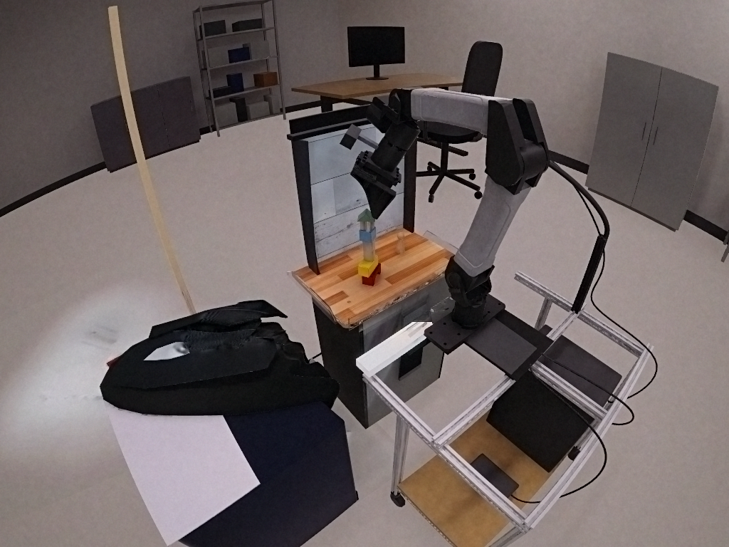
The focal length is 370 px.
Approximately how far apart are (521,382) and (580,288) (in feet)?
0.855

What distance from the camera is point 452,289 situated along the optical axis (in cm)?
68.5

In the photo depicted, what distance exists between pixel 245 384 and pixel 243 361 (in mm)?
48

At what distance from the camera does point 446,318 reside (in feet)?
2.461

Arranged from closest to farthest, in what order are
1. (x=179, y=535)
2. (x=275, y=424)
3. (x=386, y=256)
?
(x=179, y=535), (x=275, y=424), (x=386, y=256)

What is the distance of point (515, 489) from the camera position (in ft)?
2.486

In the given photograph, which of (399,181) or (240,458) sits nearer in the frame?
(240,458)

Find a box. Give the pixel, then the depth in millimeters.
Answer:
(235, 464), 578 millimeters

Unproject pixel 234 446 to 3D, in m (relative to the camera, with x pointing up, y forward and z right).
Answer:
(-0.325, 0.609, -0.245)

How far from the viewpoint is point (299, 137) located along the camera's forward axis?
0.755 m

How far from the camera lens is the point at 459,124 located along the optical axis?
54.2cm

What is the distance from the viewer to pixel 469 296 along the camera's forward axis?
2.296 feet

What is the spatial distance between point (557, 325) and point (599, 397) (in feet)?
0.637

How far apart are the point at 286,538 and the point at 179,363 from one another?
506mm

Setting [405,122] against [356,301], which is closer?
[405,122]

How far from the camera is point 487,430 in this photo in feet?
3.095

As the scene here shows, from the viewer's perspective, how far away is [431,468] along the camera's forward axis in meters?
0.865

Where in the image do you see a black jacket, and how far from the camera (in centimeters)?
(261, 359), 70.1 centimeters

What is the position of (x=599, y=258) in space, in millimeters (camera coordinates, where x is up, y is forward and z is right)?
(32, 685, 512)
